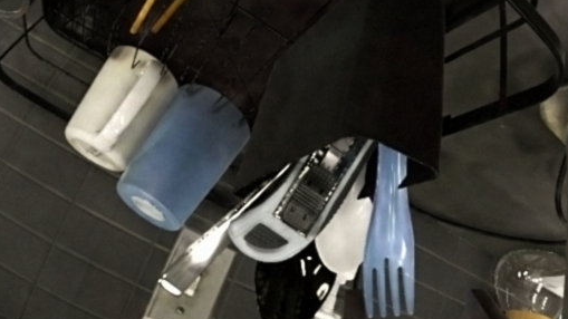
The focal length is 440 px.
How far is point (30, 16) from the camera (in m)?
0.402
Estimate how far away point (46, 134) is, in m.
0.397
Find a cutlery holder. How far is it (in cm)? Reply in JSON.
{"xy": [358, 73], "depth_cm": 18.5}
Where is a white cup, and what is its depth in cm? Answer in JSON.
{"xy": [125, 103], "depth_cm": 31.7}
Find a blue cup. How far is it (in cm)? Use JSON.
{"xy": [199, 145], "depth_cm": 36.9}
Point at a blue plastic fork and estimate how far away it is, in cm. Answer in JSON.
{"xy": [398, 237], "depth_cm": 22.8}
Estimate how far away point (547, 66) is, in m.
0.292
